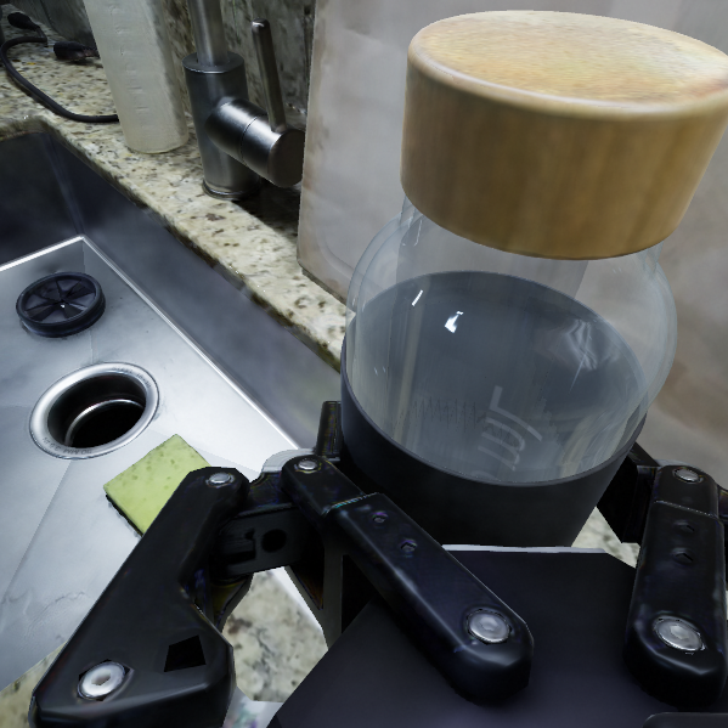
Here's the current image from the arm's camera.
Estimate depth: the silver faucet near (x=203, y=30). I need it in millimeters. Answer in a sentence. From the lens, the silver faucet near (x=203, y=30) is about 391 mm away.
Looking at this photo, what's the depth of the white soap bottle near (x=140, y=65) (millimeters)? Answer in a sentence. The image puts the white soap bottle near (x=140, y=65) at a depth of 462 mm.
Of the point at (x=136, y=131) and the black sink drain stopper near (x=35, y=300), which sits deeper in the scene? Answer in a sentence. From the camera's viewpoint, the farther of the point at (x=136, y=131) and the black sink drain stopper near (x=35, y=300) is the black sink drain stopper near (x=35, y=300).
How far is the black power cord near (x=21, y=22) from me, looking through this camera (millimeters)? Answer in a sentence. The distance from the camera to the black power cord near (x=21, y=22) is 728 mm.
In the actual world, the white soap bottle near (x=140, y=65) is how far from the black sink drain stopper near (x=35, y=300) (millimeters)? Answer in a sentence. Measured in 3D, the distance from the white soap bottle near (x=140, y=65) to the black sink drain stopper near (x=35, y=300) is 278 mm.
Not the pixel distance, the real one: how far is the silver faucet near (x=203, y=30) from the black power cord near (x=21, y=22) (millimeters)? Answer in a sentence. The real-world distance between the silver faucet near (x=203, y=30) and the black power cord near (x=21, y=22) is approximately 532 mm.
